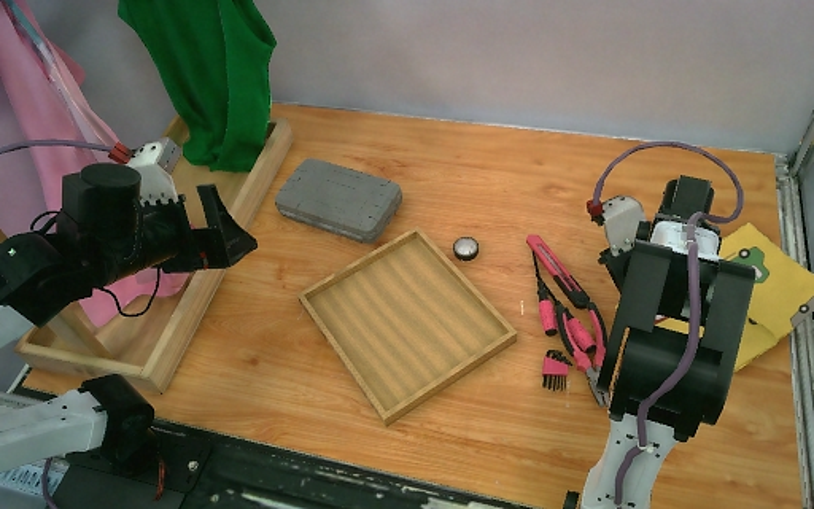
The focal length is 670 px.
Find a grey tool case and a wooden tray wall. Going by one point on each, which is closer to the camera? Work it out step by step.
Grey tool case: at (329, 196), depth ≈ 114.0 cm
Wooden tray wall: at (507, 328), depth ≈ 97.3 cm
Comparison: 97.3 < 114.0
Closer: wooden tray wall
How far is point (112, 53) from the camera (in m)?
1.219
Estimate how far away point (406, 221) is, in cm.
115.5
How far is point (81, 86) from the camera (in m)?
1.158
